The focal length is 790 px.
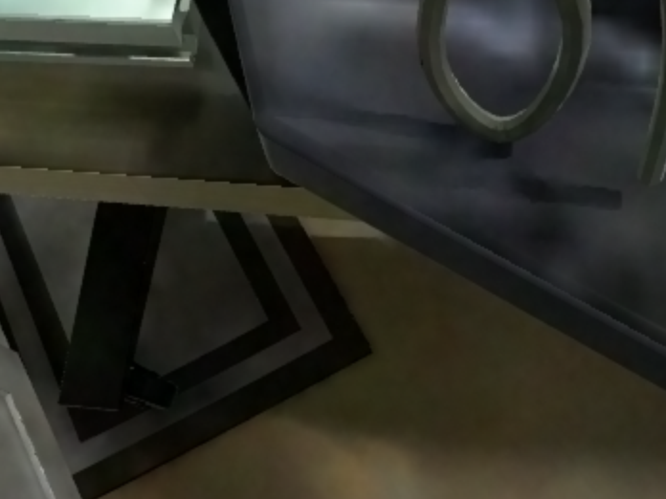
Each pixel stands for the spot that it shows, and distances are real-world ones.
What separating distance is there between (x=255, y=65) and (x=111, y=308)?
2.666 ft

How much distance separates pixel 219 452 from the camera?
1.016m

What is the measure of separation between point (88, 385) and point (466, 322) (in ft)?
1.560

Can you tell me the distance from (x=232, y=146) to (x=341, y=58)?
13.4 cm

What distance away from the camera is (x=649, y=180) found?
0.136 meters

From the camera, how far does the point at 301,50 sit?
0.168 m

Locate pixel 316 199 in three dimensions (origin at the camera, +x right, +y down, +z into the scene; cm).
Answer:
(-0.6, -1.9, 29.4)

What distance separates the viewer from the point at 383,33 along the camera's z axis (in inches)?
6.66

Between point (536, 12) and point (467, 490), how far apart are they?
88.0 centimetres

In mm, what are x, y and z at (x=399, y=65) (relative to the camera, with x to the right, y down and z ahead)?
(14, -39, 165)

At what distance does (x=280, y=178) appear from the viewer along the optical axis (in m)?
0.287

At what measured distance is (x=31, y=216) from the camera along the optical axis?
1.162m

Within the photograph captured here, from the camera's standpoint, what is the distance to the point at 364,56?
16.7cm

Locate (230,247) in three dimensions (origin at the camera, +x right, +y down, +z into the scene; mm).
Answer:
(-142, -4, 1112)

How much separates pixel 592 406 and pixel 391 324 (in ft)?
0.906

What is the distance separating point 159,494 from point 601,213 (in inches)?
37.40

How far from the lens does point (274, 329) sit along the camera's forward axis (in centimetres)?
106.1

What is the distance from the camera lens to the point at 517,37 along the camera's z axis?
0.546 ft
